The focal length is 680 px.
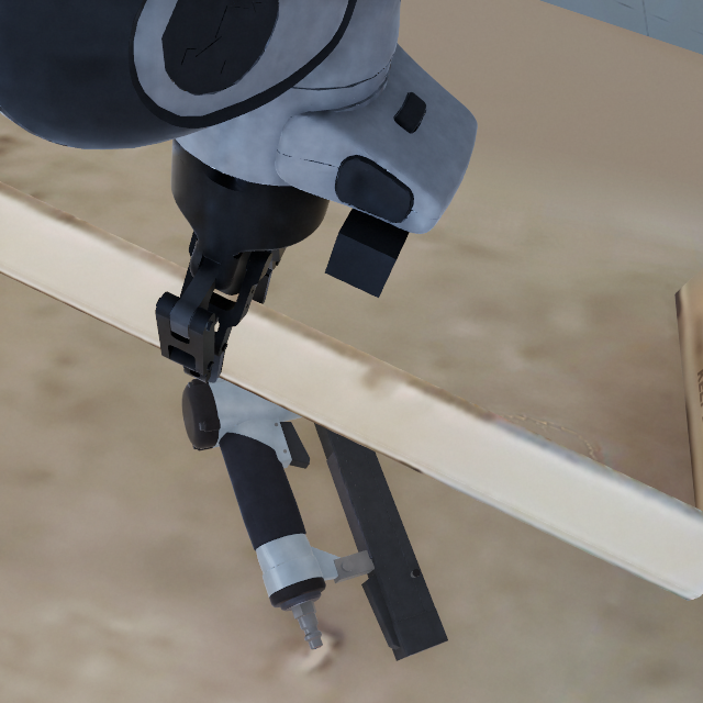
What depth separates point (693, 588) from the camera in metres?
0.403

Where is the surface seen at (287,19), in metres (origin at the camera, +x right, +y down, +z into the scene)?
(-0.016, -0.081, 0.165)

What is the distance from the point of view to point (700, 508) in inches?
23.28

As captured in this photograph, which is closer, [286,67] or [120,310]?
[286,67]

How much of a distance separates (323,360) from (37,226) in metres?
0.198

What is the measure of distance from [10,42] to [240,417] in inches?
14.79

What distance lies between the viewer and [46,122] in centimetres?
15.3

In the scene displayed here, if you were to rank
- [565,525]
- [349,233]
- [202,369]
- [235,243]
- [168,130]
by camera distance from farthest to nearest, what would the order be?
[565,525], [202,369], [235,243], [349,233], [168,130]

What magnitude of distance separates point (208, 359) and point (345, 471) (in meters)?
0.192

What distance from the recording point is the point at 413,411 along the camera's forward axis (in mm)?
422

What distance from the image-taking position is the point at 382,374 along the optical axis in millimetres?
431

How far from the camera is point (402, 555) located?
48.5 centimetres

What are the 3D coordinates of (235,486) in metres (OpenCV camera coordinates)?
(-0.081, 0.095, 0.479)

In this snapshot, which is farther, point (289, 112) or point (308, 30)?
point (289, 112)

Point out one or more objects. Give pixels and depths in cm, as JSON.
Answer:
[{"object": "light wooden strip", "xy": [409, 410], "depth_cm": 42.1}]

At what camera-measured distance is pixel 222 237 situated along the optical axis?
303 mm

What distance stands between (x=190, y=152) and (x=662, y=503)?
353 mm

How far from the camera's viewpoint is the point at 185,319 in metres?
0.308
